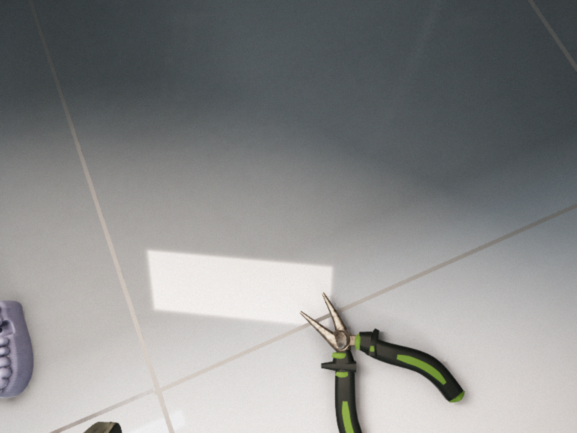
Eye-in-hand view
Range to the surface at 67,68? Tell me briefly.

In this image, the depth of the surface at 67,68 is roughly 15.9in.

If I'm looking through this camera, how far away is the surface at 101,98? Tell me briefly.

The camera sees the surface at 101,98 at a depth of 15.5in.

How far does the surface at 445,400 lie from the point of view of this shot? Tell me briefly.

Measured from the camera, the surface at 445,400 is 12.3in away.

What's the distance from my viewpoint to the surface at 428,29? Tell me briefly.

The surface at 428,29 sits 14.8in from the camera.

